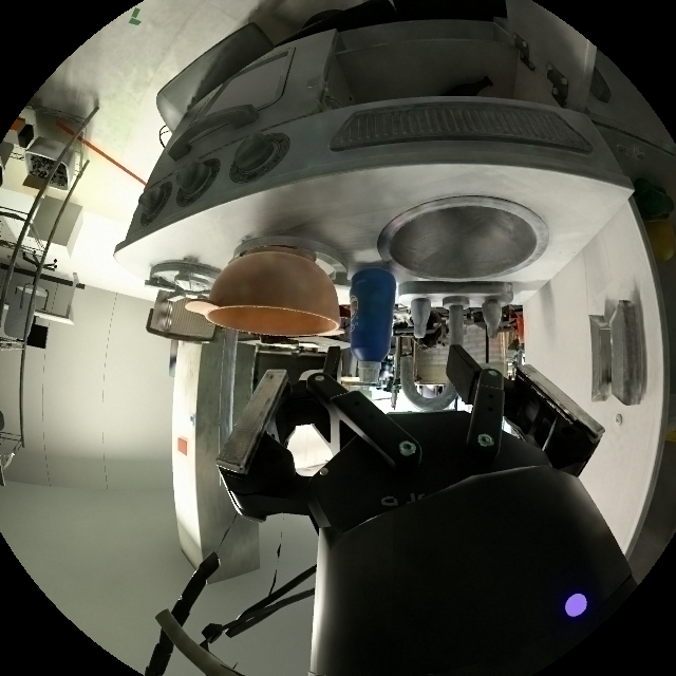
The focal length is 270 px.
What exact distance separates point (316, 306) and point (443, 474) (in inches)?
5.72

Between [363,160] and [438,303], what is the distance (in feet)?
0.83

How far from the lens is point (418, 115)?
0.445ft

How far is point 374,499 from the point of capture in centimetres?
6.2

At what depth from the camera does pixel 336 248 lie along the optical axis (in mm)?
251

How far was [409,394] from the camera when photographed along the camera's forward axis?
0.36 metres

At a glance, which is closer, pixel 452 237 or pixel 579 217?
pixel 579 217

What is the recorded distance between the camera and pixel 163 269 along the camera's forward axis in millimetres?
283

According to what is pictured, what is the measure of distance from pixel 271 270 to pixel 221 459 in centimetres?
14.0

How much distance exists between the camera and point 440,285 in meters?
0.31

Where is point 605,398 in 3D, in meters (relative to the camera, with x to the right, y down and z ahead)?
(0.212, 0.048, 0.133)

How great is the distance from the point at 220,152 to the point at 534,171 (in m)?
0.27

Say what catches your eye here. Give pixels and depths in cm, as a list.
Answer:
- blue soap bottle (377, 312): 27.1 cm
- tap spout (428, 402): 33.4 cm
- oven knob (146, 198): 21.0 cm
- pink orange bowl (282, 296): 17.7 cm
- sink basin (474, 233): 26.1 cm

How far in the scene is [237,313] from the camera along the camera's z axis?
262mm

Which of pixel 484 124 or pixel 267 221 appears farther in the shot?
pixel 267 221

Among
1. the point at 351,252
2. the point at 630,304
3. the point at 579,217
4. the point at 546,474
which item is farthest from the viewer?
the point at 351,252

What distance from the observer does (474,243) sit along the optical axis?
0.27 m

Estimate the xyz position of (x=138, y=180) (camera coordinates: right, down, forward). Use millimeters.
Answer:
(-1205, -955, 1107)
